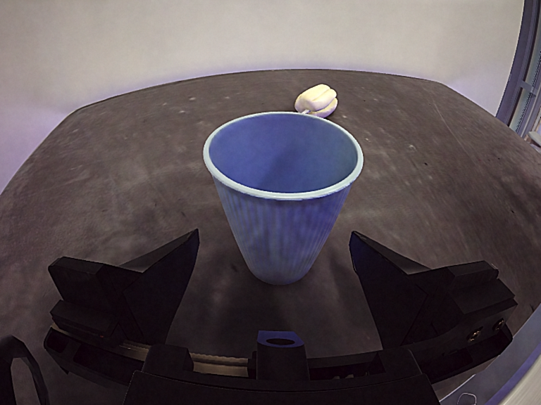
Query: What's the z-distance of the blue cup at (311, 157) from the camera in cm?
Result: About 16.2 cm
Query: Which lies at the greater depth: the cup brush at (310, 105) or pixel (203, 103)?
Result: Pixel (203, 103)
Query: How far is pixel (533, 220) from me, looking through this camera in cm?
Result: About 21.1 cm
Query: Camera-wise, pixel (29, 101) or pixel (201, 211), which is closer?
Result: Pixel (201, 211)
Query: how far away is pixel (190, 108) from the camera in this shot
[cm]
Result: About 42.7 cm
